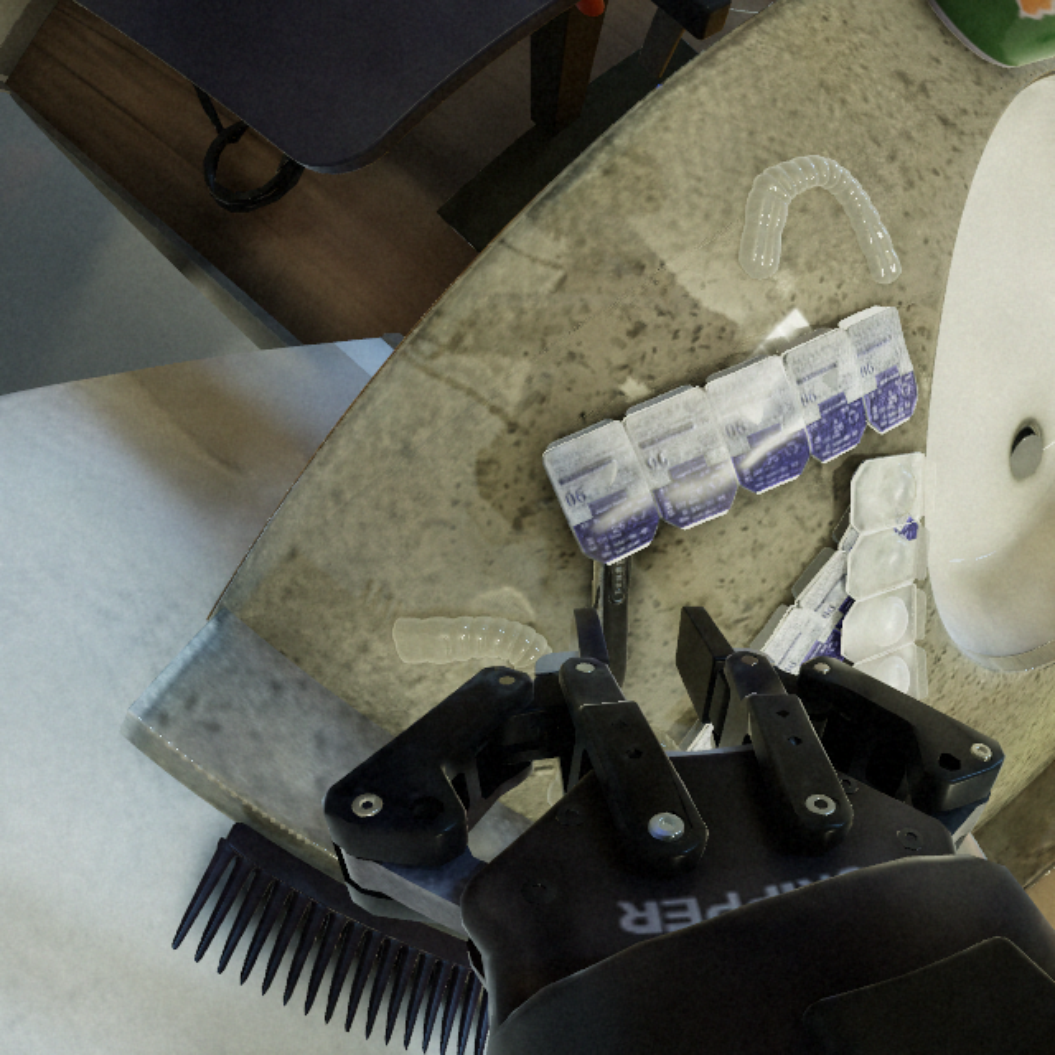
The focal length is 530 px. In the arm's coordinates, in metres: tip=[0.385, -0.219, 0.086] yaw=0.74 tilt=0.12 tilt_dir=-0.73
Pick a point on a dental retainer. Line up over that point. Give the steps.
Dental retainer: pixel (515, 640)
Going straight down, the gripper lands at: (624, 597)
Offset right in the image ≈ -0.041 m
Offset up in the image ≈ -0.018 m
Image right, in the arm's axes = (cos(yaw), sin(yaw)) = (cos(0.74), sin(0.74)) = (0.738, 0.674)
Image up, in the arm's axes = (-sin(yaw), cos(yaw)) = (-0.674, 0.738)
Move = offset right · image right + offset up · image up = -0.041 · (0.738, 0.674) + (-0.018) · (-0.674, 0.738) = (-0.018, -0.041) m
Target = tip + move = (0.385, -0.219) + (-0.018, -0.041) = (0.367, -0.260) m
Length of the move = √((-0.018)² + (-0.041)²) = 0.045 m
Lined up already (within 0.02 m)? 0.045 ≥ 0.02, so no
